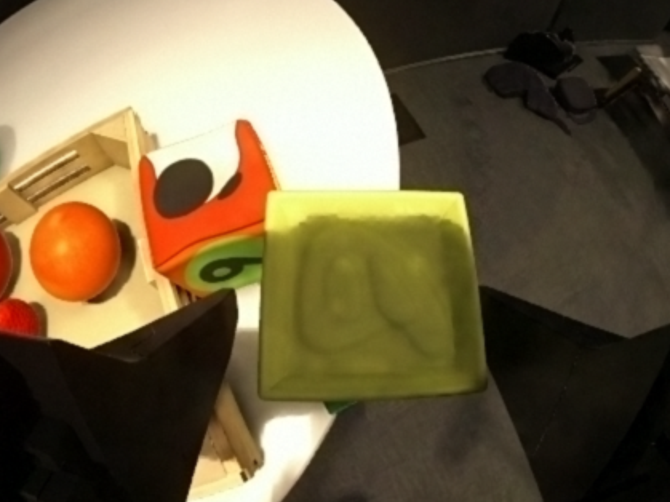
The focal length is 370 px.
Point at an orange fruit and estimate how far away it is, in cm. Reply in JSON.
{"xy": [67, 248], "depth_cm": 18.6}
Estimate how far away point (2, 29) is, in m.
0.419
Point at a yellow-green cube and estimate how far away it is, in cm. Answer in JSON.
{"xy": [360, 328], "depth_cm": 8.7}
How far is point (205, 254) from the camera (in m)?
0.183
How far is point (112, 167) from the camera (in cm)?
28.1
